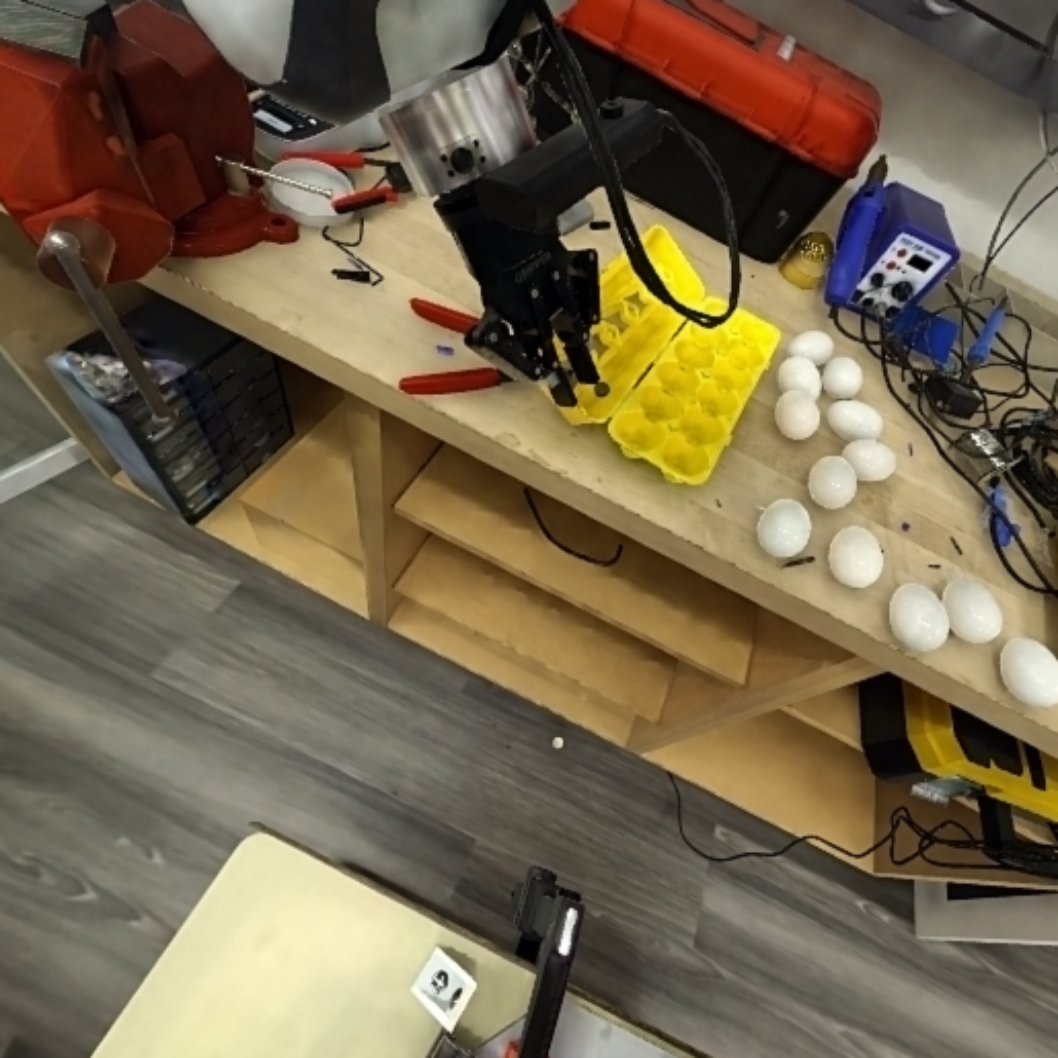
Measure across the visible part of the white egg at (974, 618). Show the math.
Actual span ≈ 5.9 cm
Edge pixels: (963, 579), (982, 642)
Span in pixels = sqrt((982 - 963)^2 + (642 - 579)^2) = 66 px
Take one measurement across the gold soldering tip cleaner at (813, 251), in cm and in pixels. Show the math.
Actual span ≈ 8.8 cm
Edge pixels: (790, 283), (827, 234)
Span in pixels = sqrt((827 - 790)^2 + (283 - 234)^2) = 61 px
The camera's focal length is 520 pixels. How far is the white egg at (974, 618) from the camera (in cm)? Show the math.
Depth = focal length * actual span / span in pixels = 520 * 5.9 / 66 = 46.5 cm
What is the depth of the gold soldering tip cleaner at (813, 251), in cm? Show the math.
Depth = focal length * actual span / span in pixels = 520 * 8.8 / 61 = 75.0 cm
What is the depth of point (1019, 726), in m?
0.50
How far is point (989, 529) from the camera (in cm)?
61.7
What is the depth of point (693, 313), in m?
0.34
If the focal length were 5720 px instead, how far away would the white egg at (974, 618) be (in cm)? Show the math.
Depth = focal length * actual span / span in pixels = 5720 * 5.9 / 66 = 511.3 cm
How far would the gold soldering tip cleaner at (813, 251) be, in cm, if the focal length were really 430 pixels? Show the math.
Depth = focal length * actual span / span in pixels = 430 * 8.8 / 61 = 62.0 cm
